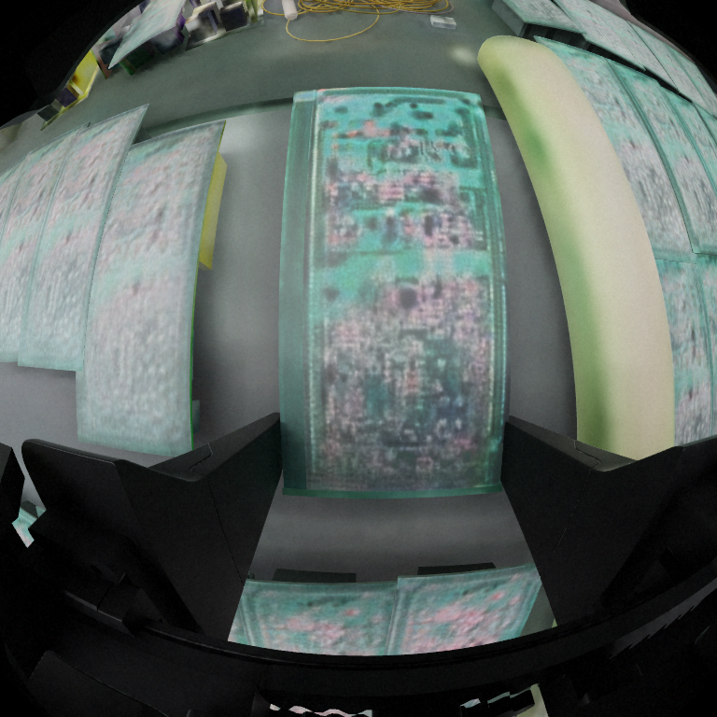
Q1. How much distance separates the camera from the grey-green circuit board seen at x=86, y=161? Tell me briefly.
A1. Looks like 114 mm.

Q2. Tell me how far into the scene the green circuit board seen at x=377, y=356 sits, measured from the camera. Tell me briefly.
A2. About 94 mm from the camera.

Q3. In this picture, how far from the camera is the pale yellow roll seen at x=619, y=241? Tell me briefly.
A3. About 94 mm.

